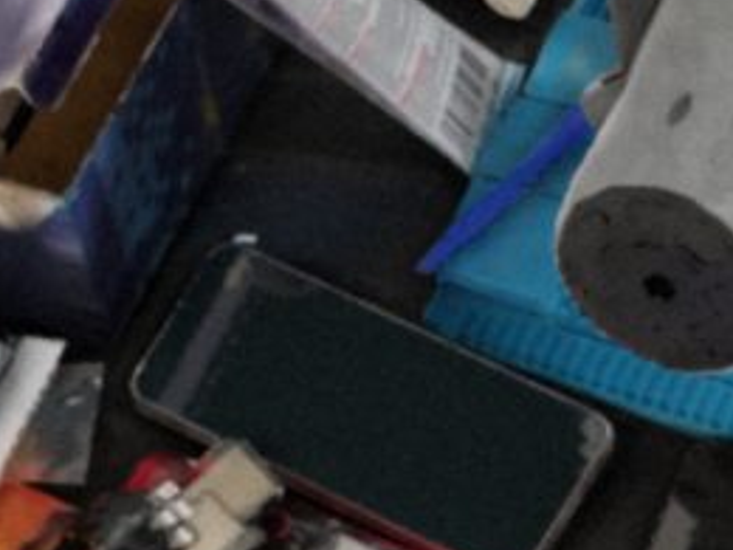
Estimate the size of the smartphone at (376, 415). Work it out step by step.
Physical size ≈ 16.5 cm
Edges: (171, 313), (572, 513)
Size in the image = √((572 - 171)² + (513 - 313)²) = 448 px
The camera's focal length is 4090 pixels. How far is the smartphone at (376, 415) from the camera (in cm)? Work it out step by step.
Depth = focal length × physical size / size in the image = 4090 × 16.5 / 448 = 150.6 cm
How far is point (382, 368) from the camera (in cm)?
143.7
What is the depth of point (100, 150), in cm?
141.5
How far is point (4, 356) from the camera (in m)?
1.436
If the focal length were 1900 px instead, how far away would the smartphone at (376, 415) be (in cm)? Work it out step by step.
Depth = focal length × physical size / size in the image = 1900 × 16.5 / 448 = 70.0 cm
